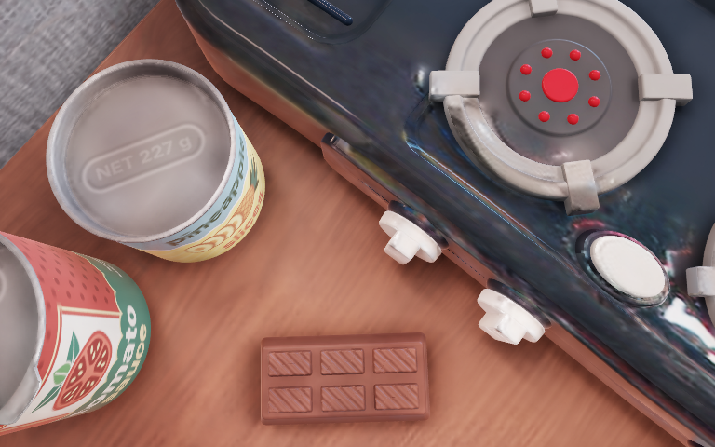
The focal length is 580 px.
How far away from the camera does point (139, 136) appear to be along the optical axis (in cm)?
20.7

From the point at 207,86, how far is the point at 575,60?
0.433ft

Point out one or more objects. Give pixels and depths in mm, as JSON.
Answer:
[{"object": "chocolate", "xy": [374, 374], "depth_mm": 226}]

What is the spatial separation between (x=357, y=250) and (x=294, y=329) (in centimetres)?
4.2

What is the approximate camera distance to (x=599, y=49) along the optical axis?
0.696 feet

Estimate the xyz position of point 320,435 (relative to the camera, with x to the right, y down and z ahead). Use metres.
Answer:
(-0.015, 0.085, 0.233)

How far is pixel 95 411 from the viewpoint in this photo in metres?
0.237

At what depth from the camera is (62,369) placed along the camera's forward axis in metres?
0.176

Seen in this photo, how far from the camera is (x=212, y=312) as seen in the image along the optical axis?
0.800 feet

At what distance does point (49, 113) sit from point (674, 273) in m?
0.274

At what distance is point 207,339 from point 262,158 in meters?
0.081

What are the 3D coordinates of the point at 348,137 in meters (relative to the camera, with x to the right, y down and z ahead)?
(-0.003, -0.032, 0.214)

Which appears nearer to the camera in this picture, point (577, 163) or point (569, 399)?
point (577, 163)

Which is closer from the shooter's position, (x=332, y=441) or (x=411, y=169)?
(x=411, y=169)

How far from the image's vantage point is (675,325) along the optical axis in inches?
7.74

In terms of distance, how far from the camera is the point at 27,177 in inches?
10.15

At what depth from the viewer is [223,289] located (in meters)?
0.246

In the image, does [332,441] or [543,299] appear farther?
[332,441]
